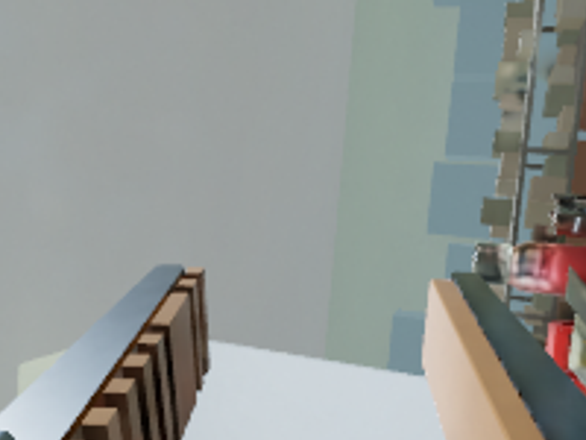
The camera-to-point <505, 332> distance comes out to 5.2 cm.
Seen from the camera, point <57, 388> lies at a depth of 4.5 cm.
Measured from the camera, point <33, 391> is 4.5 cm away.
